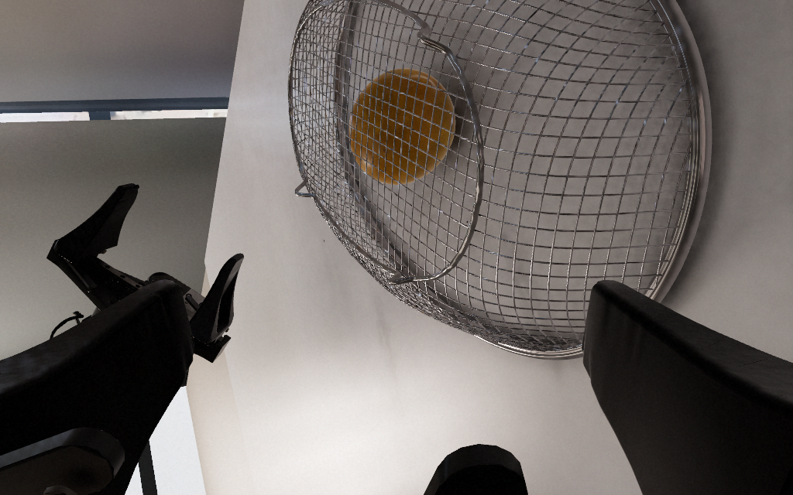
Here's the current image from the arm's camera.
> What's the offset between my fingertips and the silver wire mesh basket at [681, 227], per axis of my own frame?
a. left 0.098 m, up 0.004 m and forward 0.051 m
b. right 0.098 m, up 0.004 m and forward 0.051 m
b
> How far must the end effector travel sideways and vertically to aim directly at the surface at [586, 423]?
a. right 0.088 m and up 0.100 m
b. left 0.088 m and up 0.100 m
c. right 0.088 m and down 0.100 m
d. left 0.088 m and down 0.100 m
c
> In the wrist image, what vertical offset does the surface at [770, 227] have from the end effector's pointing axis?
Up 0.010 m
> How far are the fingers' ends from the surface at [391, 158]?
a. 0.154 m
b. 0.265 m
a
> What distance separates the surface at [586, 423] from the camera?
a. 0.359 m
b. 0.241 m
b
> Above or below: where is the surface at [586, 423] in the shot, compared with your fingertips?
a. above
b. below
b
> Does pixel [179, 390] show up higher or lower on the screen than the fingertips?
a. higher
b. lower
b
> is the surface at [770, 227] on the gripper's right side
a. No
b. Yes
b
